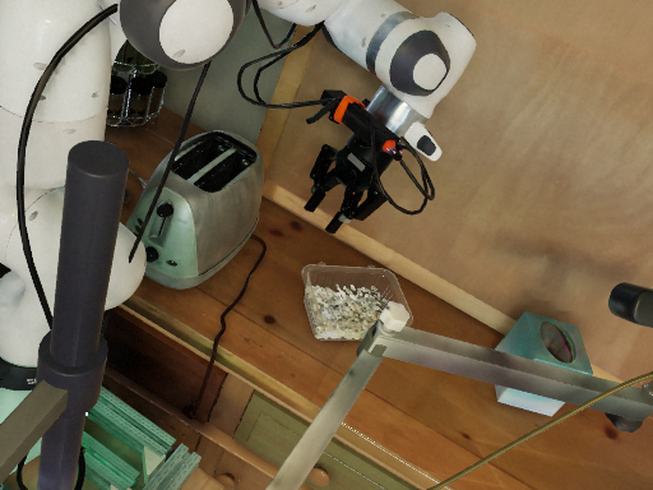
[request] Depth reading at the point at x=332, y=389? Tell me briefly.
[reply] 105.0 cm or so.
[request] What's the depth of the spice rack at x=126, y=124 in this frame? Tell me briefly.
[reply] About 135.6 cm.
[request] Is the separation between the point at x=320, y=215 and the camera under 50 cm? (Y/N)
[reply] N
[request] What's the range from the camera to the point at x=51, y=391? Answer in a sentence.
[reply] That's 42.7 cm.
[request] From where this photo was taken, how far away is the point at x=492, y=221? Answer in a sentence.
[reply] I'd say 118.1 cm.
